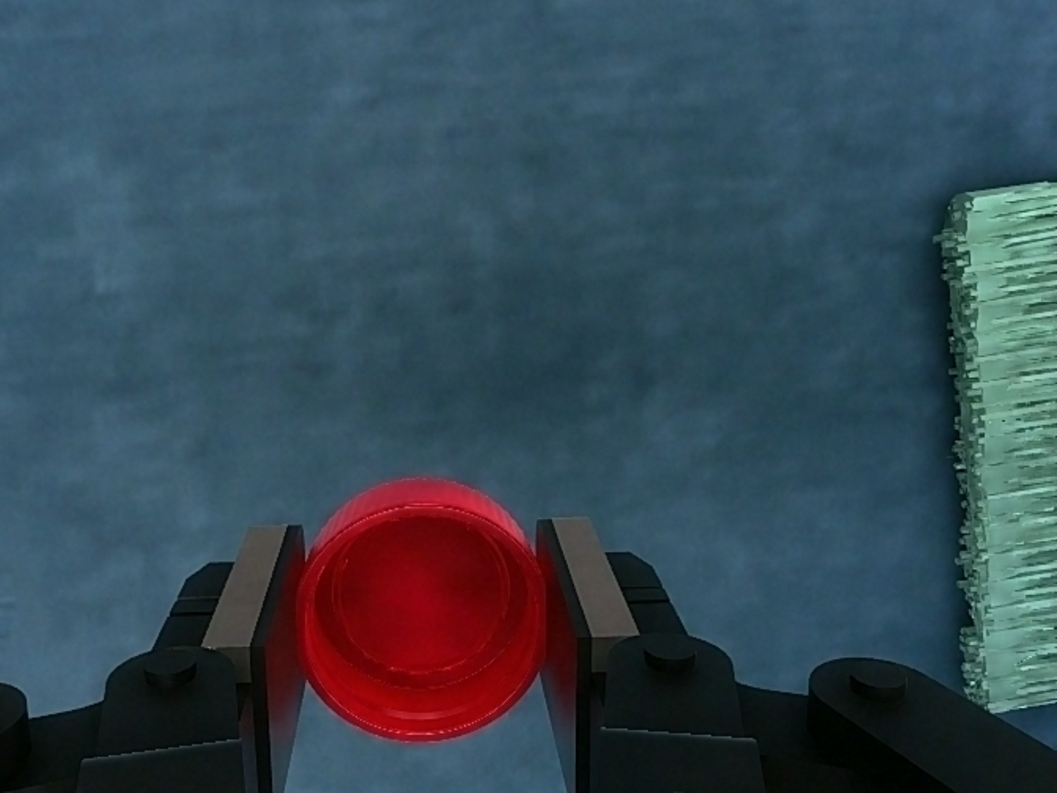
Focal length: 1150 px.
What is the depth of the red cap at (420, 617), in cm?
14.8
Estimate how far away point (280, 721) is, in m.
0.128
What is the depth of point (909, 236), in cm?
24.0
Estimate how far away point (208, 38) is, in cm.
22.5
